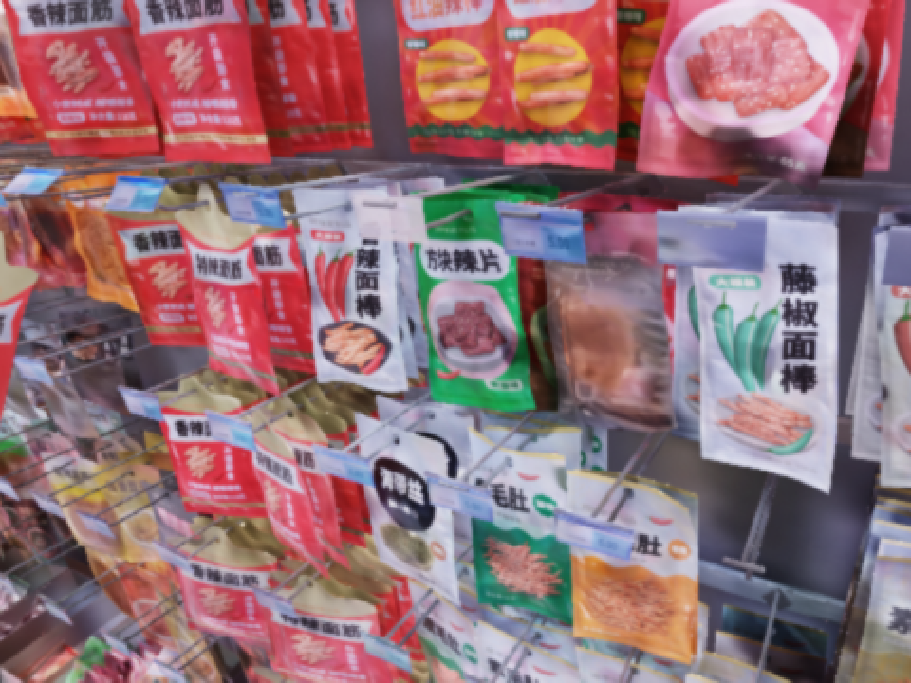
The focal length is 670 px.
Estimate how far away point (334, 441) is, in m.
0.975
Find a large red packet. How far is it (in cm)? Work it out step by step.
Position in the image: (221, 306)
Opposite edges: (207, 184), (249, 380)
Span in pixels = sqrt((249 - 207)**2 + (380 - 184)**2) = 200 px
Actual span ~ 26.9 cm
Depth = focal length * actual span / span in pixels = 670 * 26.9 / 200 = 90.1 cm
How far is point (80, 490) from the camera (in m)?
1.453
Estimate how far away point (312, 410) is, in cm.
97.2
